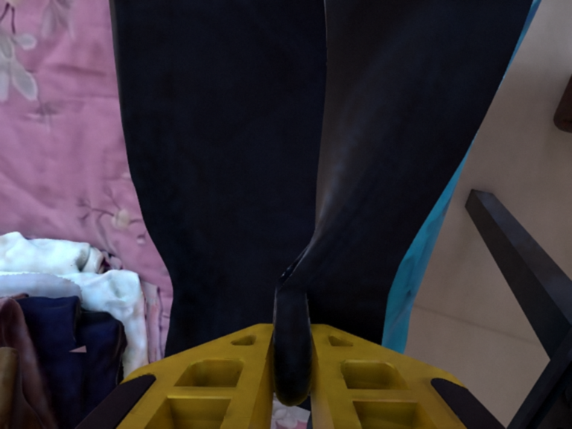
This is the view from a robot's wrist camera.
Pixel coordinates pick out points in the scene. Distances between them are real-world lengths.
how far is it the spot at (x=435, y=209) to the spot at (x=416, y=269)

About 2.6 in.

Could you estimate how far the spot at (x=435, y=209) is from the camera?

About 11.9 in.

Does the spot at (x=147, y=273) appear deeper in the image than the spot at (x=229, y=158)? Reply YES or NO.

YES.

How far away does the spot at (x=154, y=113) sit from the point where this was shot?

About 11.1 in.

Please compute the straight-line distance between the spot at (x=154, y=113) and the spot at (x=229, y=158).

About 3.0 in.

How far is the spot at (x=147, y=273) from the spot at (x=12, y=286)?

About 5.4 in.

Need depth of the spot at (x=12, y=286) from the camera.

About 13.7 in.

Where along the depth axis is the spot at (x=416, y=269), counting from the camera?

About 13.0 in.

